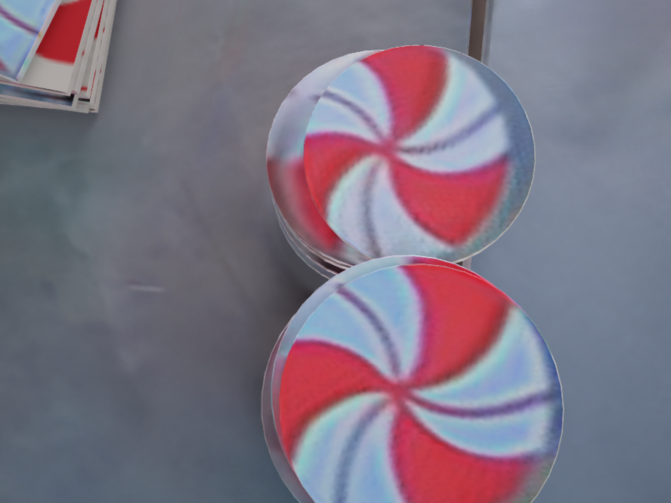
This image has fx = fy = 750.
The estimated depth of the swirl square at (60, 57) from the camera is 0.381 m.
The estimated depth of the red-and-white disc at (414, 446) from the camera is 0.260 m.
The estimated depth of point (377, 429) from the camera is 0.262 m.
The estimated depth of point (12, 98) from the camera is 0.391 m.
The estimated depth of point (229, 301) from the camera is 0.391 m.
